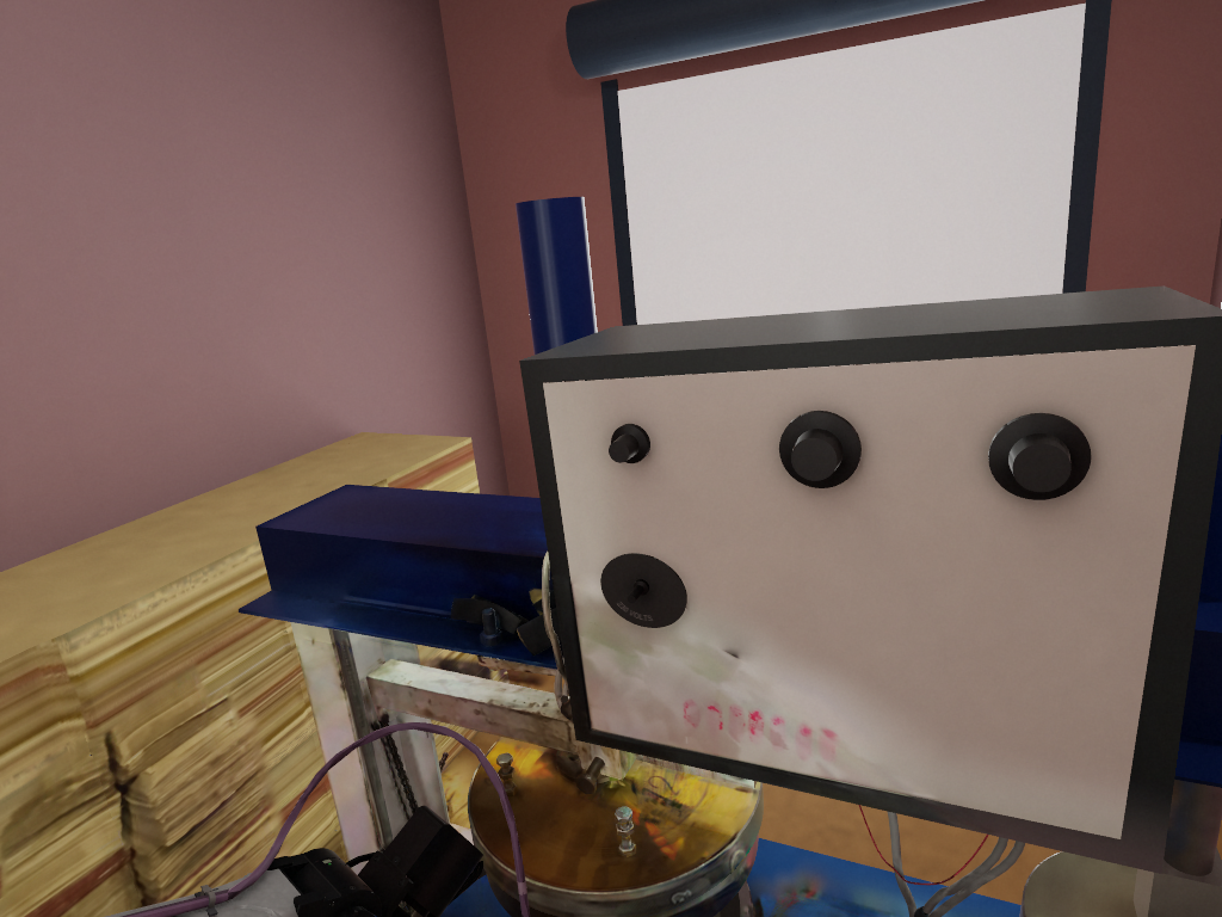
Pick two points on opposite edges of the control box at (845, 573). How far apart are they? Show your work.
Actual span ≈ 29.8 cm
Endpoints: (816, 794), (882, 306)
Apparent span = √((882 - 816)² + (794 - 306)²) = 492 px
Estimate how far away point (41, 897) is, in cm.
142.6
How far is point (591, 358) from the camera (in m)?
0.429
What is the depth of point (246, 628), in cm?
175.8
